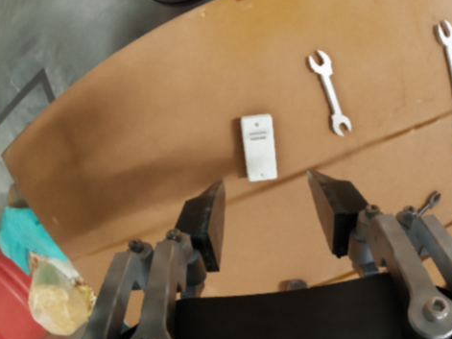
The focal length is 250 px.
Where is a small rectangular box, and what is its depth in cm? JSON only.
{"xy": [262, 154], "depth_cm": 17.9}
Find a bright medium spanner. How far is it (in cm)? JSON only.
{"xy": [448, 41], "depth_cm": 15.0}
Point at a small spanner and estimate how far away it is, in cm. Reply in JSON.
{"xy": [329, 89], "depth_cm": 17.1}
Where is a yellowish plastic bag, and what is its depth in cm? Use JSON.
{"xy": [49, 302], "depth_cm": 23.5}
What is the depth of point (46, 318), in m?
0.232
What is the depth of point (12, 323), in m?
0.319
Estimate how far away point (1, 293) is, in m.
0.334
